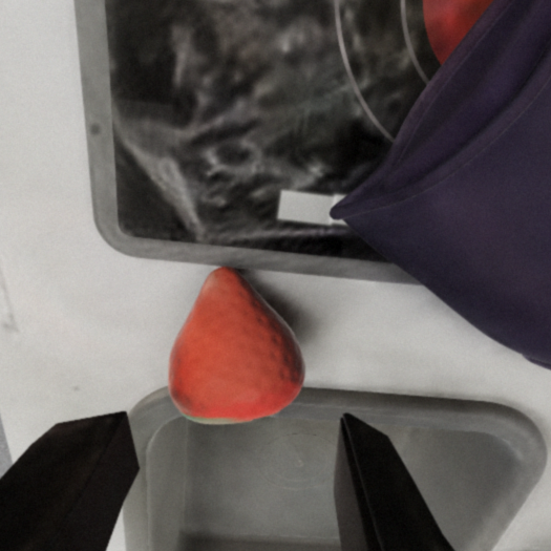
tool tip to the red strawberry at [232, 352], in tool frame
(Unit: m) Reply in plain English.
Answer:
Estimate: 0.000 meters to the left, 0.019 meters up and 0.012 meters forward.
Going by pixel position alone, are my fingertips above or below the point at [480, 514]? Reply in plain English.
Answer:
In the picture, the fingertips are above the point at [480, 514].
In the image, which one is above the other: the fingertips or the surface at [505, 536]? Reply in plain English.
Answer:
The fingertips appear above the surface at [505, 536] in the image.
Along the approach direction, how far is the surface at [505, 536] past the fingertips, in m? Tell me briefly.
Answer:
The surface at [505, 536] is 0.047 meters ahead.
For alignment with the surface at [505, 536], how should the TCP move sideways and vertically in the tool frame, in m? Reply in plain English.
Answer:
0.128 meters to the right and 0.126 meters down, then it's aligned.
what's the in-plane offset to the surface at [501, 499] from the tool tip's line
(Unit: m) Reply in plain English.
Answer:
0.114 meters to the right and 0.089 meters down, then it's aligned.
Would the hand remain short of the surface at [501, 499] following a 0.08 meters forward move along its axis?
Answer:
No
